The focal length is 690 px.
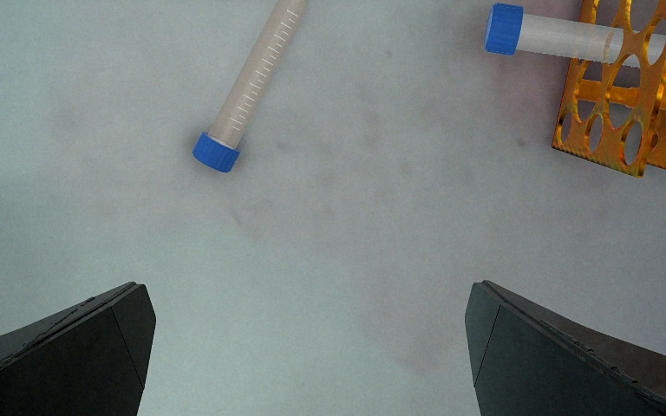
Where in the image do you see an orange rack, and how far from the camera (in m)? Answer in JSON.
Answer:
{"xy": [655, 117], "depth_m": 0.251}

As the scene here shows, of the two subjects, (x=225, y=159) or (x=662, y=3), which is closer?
(x=662, y=3)

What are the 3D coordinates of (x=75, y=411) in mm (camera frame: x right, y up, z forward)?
(-34, -27, 92)

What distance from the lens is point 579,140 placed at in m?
0.316

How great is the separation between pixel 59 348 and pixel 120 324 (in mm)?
22

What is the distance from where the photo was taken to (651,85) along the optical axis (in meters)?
0.255

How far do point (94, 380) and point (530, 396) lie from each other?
6.1cm

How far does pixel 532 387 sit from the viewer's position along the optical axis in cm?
9.1

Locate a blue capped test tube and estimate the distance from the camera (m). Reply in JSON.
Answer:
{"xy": [541, 37], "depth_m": 0.292}

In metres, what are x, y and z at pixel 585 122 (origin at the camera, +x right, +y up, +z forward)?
(0.115, 0.039, 0.312)

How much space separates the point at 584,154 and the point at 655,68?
0.199 feet

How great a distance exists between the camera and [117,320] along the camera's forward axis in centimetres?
10.7

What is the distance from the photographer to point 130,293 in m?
0.114

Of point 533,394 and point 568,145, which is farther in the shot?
point 568,145

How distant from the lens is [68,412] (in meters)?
0.090

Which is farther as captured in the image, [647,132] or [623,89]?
[623,89]

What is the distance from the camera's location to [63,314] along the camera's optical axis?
9.6 centimetres

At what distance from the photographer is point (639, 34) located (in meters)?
0.271

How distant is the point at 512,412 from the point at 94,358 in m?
0.061
